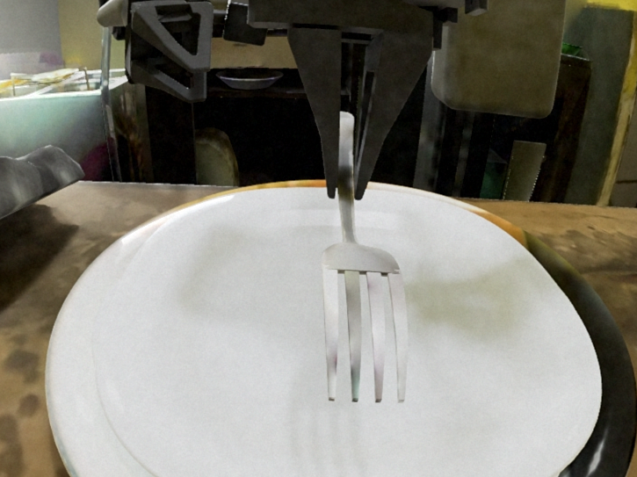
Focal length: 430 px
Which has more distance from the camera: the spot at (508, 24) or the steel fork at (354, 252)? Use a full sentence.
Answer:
Between the steel fork at (354, 252) and the spot at (508, 24), the object deeper in the scene is the spot at (508, 24).
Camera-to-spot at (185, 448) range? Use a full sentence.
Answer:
Measured from the camera, the spot at (185, 448) is 113 mm away.
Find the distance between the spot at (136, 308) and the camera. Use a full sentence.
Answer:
The image puts the spot at (136, 308) at a depth of 163 mm.
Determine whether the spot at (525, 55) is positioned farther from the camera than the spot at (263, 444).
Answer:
yes
